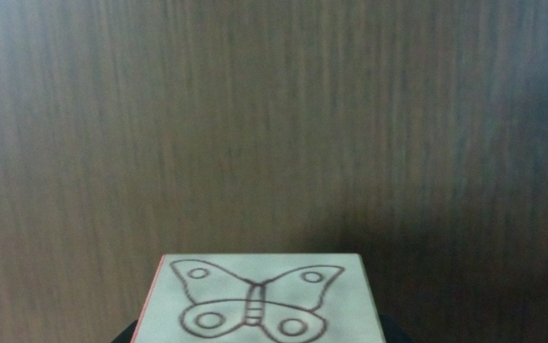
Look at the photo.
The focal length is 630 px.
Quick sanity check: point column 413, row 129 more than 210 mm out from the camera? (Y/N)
N.
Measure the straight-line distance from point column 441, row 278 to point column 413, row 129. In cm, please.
3.5 cm.
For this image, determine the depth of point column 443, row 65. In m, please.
0.126 m.
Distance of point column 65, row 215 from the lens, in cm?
13.7 cm.
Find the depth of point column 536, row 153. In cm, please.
13.2 cm.
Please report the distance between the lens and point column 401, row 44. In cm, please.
12.4 cm.
